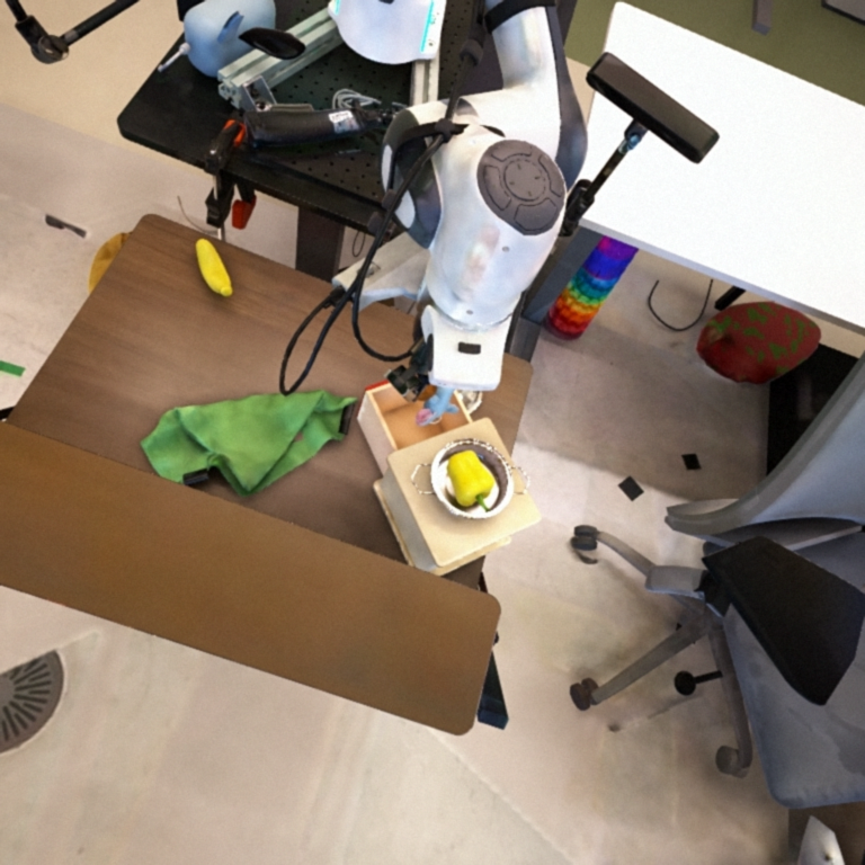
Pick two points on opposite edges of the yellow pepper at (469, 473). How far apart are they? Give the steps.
Physical size ≈ 6.7 cm
Edge pixels: (462, 452), (481, 506)
Size in pixels = √((481 - 462)² + (506 - 452)²) = 57 px
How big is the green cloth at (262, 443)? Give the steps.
Physical size ≈ 25.6 cm
Edge pixels: (149, 462), (349, 429)
Size in pixels = √((349 - 149)² + (462 - 429)²) = 203 px
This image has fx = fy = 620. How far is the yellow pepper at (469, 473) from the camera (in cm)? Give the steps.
Distance = focal length × physical size / size in pixels = 620 × 6.7 / 57 = 72.9 cm
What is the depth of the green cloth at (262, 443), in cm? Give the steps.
Distance = focal length × physical size / size in pixels = 620 × 25.6 / 203 = 78.2 cm
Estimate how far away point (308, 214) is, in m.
1.065
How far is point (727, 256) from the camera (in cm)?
114.6
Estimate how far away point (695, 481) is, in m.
1.804
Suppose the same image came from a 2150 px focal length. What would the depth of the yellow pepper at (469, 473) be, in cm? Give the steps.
Distance = focal length × physical size / size in pixels = 2150 × 6.7 / 57 = 252.7 cm
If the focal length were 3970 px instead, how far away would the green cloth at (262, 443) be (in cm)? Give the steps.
Distance = focal length × physical size / size in pixels = 3970 × 25.6 / 203 = 500.7 cm
